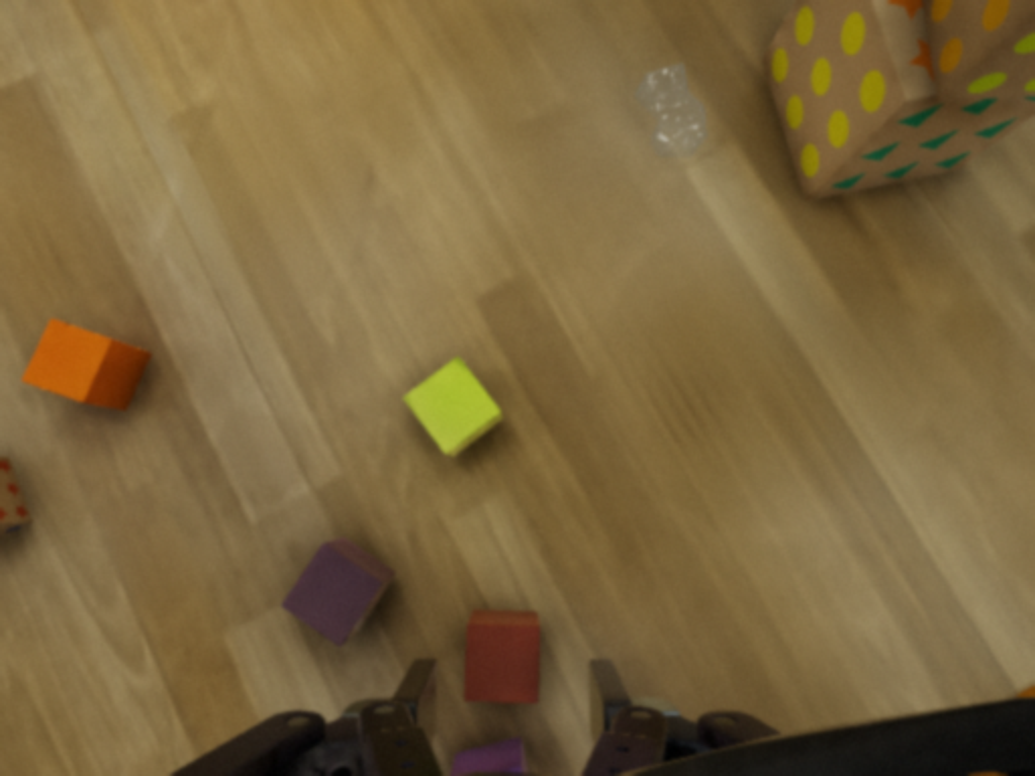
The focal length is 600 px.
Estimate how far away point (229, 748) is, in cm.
12.2
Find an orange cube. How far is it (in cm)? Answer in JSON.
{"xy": [98, 364], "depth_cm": 22.3}
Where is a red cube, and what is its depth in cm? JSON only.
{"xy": [494, 633], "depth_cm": 20.7}
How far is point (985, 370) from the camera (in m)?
0.248
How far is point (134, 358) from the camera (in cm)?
23.9
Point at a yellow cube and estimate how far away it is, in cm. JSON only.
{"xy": [453, 407], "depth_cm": 22.0}
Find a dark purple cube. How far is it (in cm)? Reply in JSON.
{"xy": [330, 595], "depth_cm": 21.0}
